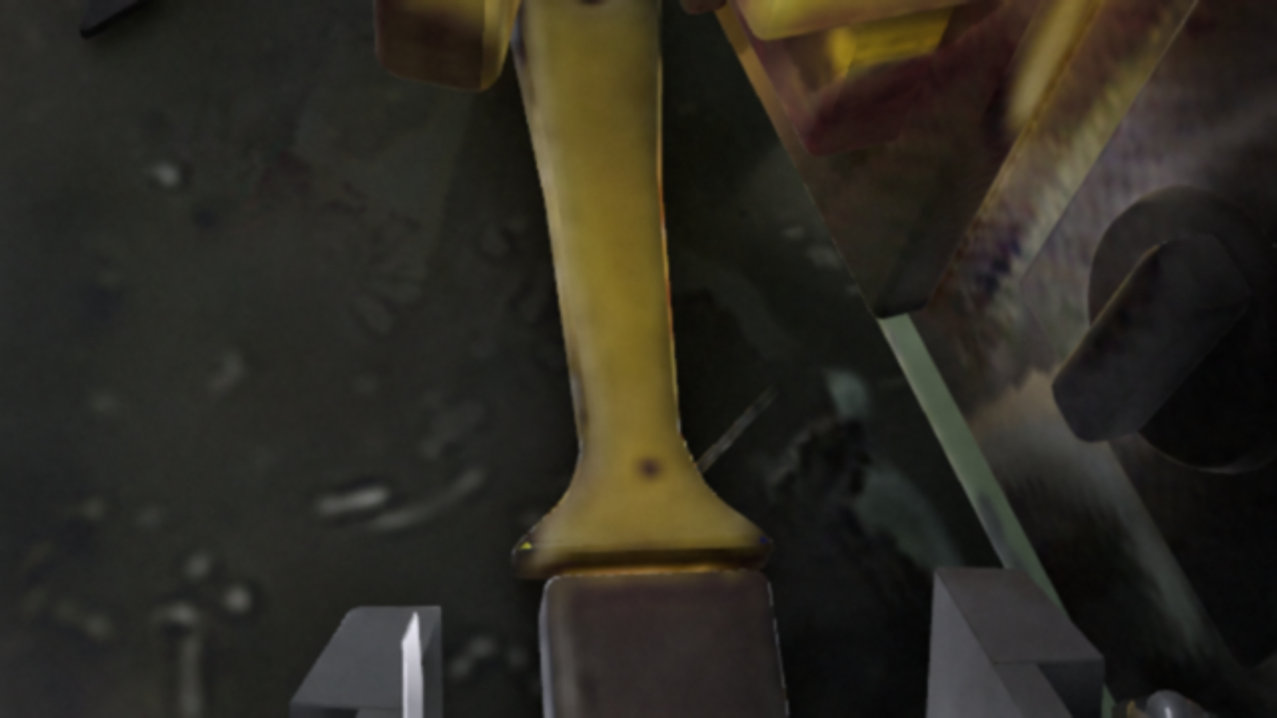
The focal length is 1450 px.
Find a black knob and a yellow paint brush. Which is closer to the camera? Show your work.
Black knob: pixel (1196, 316), depth ≈ 8.7 cm
Yellow paint brush: pixel (623, 583), depth ≈ 15.4 cm
Comparison: 8.7 < 15.4
Answer: black knob
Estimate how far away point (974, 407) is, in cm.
13.6
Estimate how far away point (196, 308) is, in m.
0.178
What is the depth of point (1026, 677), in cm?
9.6
